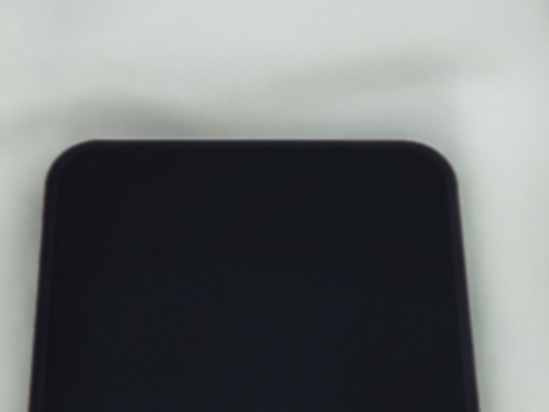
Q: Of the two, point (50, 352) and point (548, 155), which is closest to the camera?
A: point (50, 352)
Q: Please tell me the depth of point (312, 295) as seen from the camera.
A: roughly 8.2 inches
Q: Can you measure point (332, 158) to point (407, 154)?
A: roughly 0.5 inches
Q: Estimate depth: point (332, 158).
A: roughly 8.7 inches
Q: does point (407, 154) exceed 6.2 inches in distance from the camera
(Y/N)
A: Y
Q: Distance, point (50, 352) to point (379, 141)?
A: roughly 2.9 inches
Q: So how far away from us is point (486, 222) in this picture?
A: roughly 9.1 inches
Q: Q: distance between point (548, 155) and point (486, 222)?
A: roughly 0.8 inches
